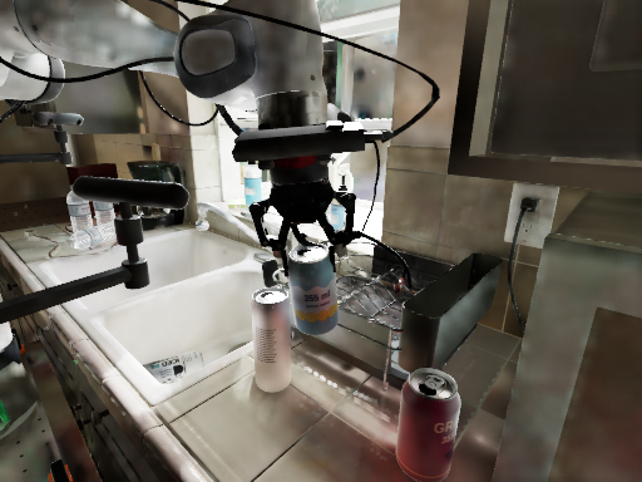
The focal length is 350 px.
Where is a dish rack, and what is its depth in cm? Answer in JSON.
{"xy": [363, 330], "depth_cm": 55.0}
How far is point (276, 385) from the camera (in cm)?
54.7
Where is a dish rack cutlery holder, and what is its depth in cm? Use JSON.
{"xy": [424, 342], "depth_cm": 48.9}
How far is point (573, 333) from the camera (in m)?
0.300
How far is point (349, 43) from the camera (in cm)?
31.1
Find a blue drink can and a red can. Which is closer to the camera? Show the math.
Blue drink can: pixel (322, 290), depth ≈ 46.8 cm
Red can: pixel (435, 414), depth ≈ 38.1 cm
Depths: 38.1 < 46.8
Closer: red can
